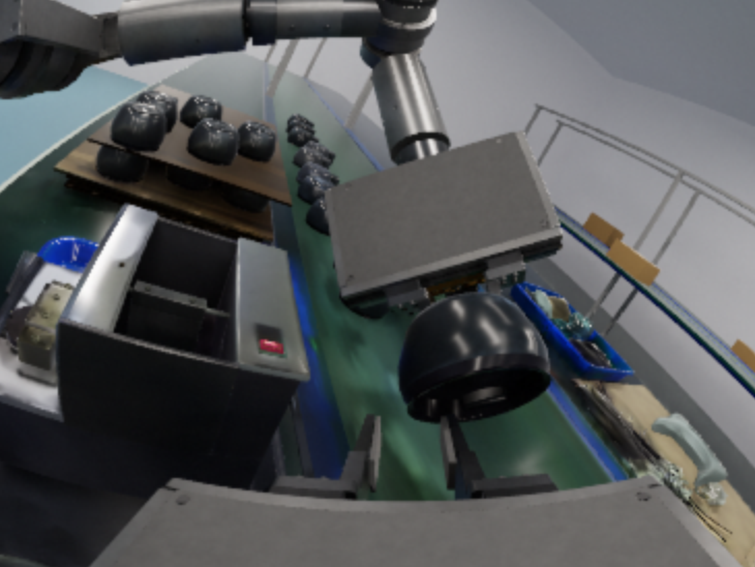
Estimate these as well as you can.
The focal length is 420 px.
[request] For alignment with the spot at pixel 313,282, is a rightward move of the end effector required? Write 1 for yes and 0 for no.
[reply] 0
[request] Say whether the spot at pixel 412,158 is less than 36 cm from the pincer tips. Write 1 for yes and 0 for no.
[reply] 1
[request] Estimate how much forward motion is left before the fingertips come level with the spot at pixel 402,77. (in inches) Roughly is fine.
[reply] Around 6 in to go.
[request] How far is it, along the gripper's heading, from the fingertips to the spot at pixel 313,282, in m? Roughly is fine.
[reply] Approx. 0.40 m.
